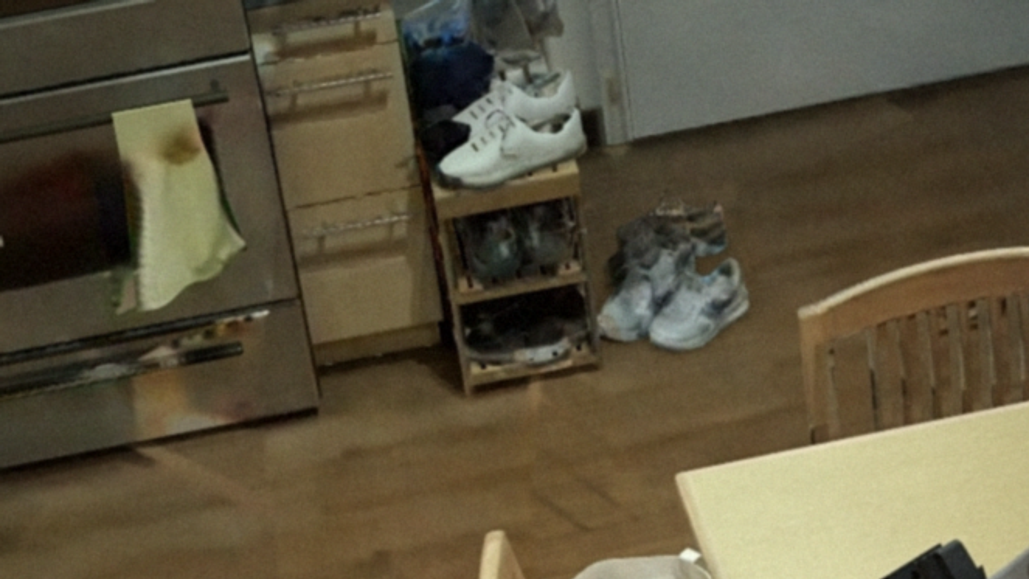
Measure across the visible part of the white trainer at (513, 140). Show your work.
Real size ≈ 26.8 cm
Opposite edges: (436, 166), (580, 119)
Size in pixels = √((580 - 436)² + (166 - 119)²) = 151 px
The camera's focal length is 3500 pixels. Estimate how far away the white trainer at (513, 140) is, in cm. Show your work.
Distance = focal length × real size / size in pixels = 3500 × 26.8 / 151 = 621.2 cm
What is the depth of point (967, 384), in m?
5.19
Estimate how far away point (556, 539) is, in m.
6.09
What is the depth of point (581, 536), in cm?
609.0
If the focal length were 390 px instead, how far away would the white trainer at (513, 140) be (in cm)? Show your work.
Distance = focal length × real size / size in pixels = 390 × 26.8 / 151 = 69.2 cm
